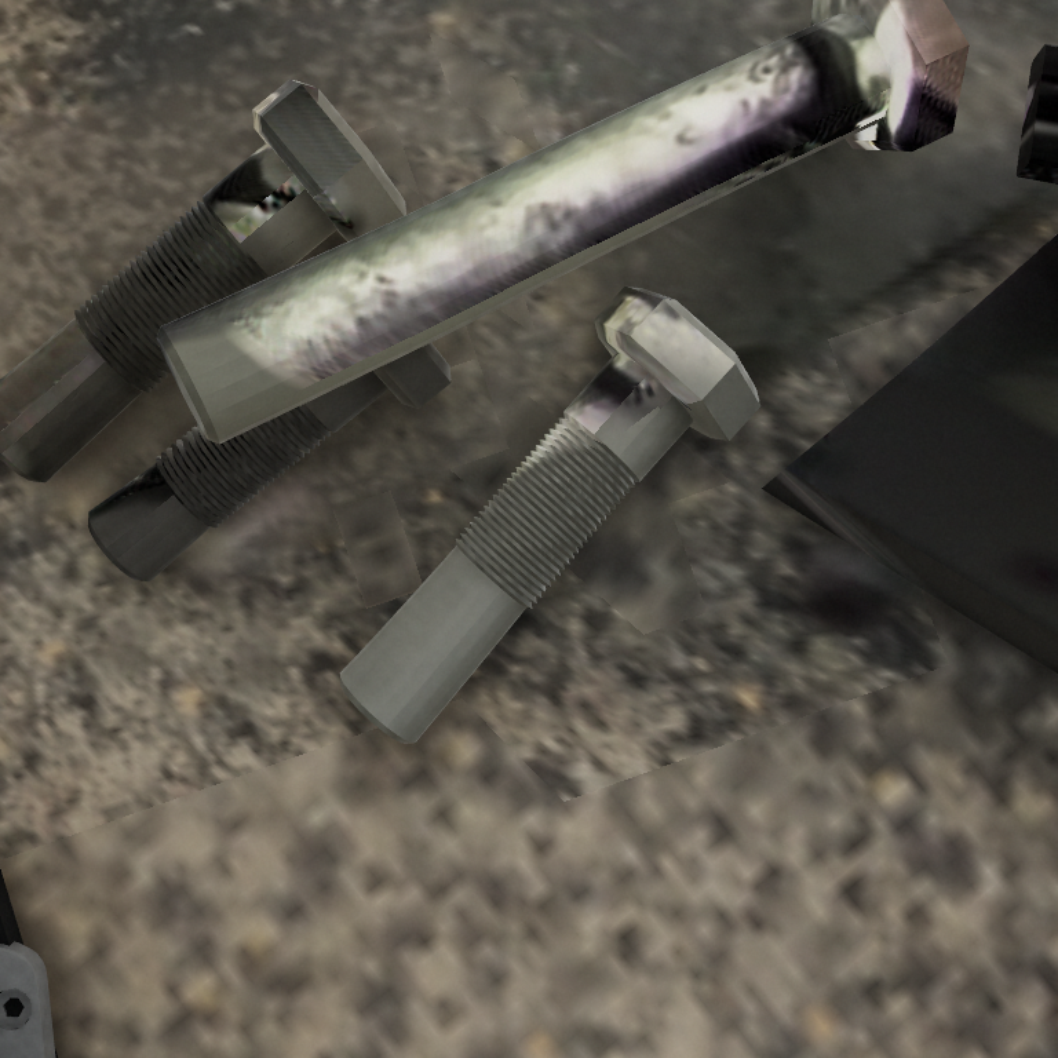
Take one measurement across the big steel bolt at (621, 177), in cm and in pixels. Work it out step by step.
Actual span: about 33.4 cm
Endpoints: (169, 368), (962, 34)
Span in pixels = sqrt((962 - 169)^2 + (368 - 34)^2) = 860 px
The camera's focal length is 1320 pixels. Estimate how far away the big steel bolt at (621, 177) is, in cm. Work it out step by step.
Distance = focal length * actual span / span in pixels = 1320 * 33.4 / 860 = 51.3 cm
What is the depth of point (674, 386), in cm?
53.2
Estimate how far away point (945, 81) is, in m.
0.534
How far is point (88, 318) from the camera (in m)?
0.552
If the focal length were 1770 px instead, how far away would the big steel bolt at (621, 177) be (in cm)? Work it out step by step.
Distance = focal length * actual span / span in pixels = 1770 * 33.4 / 860 = 68.7 cm
